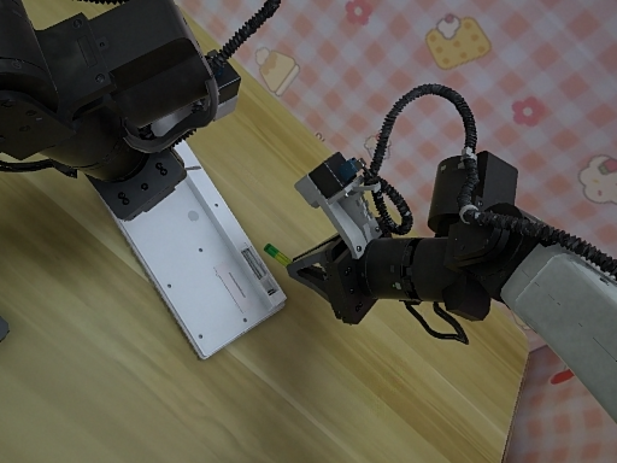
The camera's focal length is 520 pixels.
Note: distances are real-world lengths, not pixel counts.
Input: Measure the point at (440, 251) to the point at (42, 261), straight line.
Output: 375 mm
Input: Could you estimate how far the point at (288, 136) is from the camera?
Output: 745 mm
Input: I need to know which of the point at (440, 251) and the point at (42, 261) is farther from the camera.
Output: the point at (42, 261)
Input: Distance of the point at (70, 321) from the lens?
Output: 491 mm
